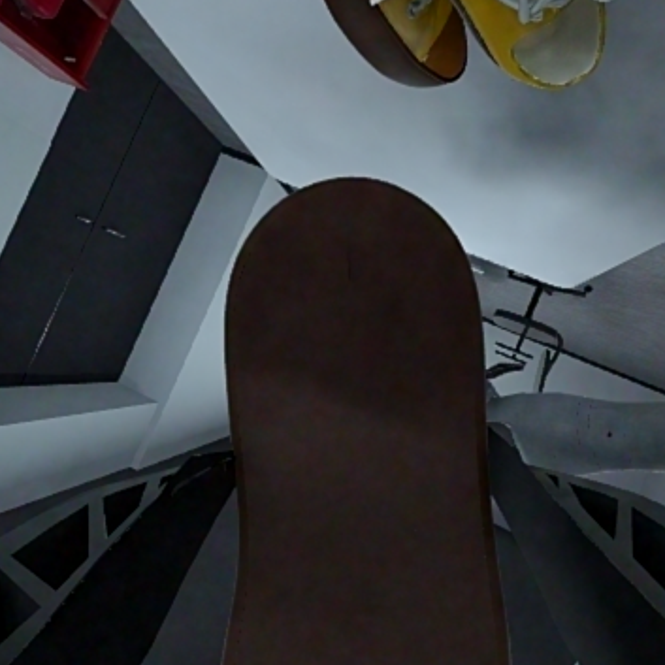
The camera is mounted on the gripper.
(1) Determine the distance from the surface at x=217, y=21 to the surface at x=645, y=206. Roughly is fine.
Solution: Approx. 52 centimeters
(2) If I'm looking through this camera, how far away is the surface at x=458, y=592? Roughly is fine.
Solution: Approx. 11 centimeters
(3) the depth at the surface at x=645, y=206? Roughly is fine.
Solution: Approx. 43 centimeters
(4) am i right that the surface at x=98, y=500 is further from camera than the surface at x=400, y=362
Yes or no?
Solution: No
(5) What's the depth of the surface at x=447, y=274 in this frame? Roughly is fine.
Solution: Approx. 10 centimeters
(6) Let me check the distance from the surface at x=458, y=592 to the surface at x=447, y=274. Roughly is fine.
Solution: Approx. 9 centimeters
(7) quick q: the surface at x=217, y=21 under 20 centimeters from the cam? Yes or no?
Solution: No
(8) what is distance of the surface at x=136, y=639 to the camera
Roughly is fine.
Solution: Approx. 8 centimeters
